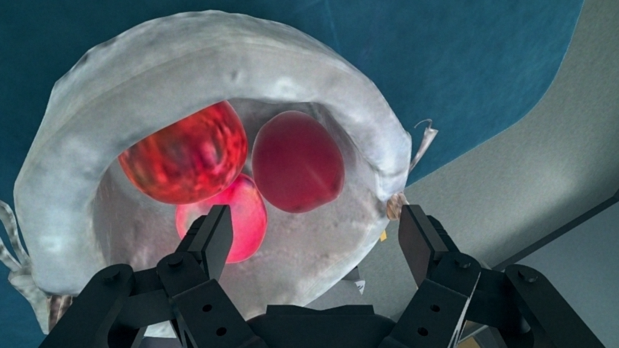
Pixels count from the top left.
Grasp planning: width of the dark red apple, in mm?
64
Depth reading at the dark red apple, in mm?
208
